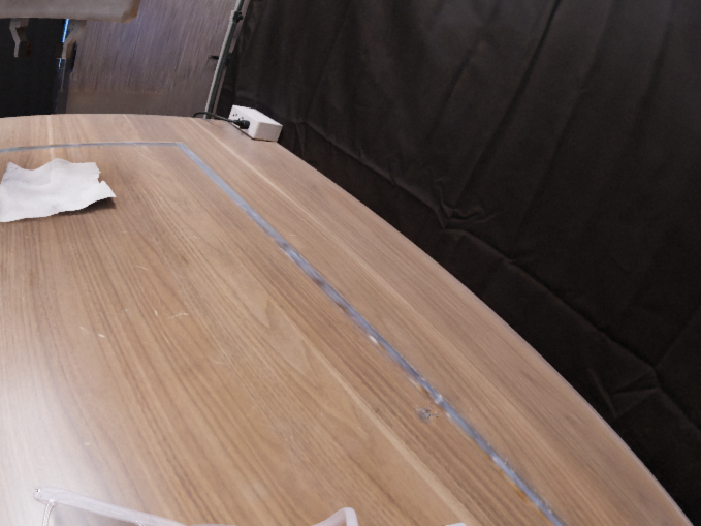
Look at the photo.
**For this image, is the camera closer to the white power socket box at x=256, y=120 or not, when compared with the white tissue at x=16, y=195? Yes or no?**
no

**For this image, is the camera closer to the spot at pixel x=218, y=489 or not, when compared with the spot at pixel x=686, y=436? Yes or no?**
yes

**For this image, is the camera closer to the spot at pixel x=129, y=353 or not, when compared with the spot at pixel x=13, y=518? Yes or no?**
no

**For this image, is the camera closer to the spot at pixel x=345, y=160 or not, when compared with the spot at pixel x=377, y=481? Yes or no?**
no

